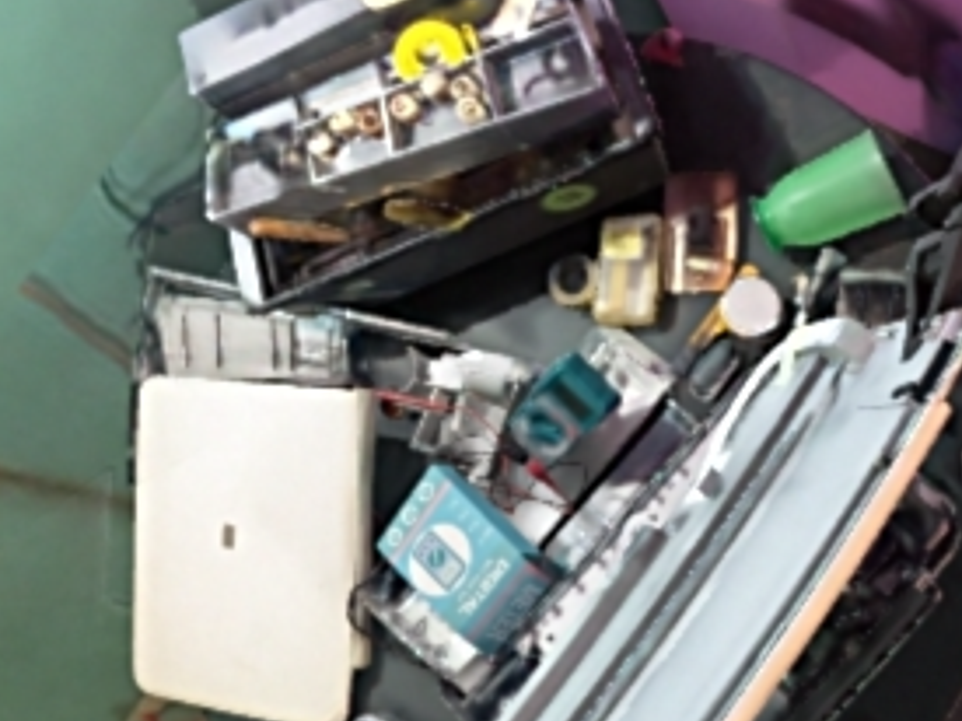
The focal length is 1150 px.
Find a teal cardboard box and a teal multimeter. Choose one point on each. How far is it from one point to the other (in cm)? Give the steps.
Teal cardboard box: pixel (456, 547), depth: about 102.3 cm
Teal multimeter: pixel (557, 418), depth: about 99.9 cm
Difference in the image plane: about 15.2 cm
Depth difference = 102.3 - 99.9 = 2.4 cm
Straight-line distance = sqrt(difference in the image plane^2 + depth difference^2) = sqrt(15.2^2 + 2.4^2) = 15.4 cm
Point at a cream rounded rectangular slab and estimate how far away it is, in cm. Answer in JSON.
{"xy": [232, 582], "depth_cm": 112.7}
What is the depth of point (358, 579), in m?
1.077
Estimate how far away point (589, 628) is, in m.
0.722
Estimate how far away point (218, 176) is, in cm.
112.6
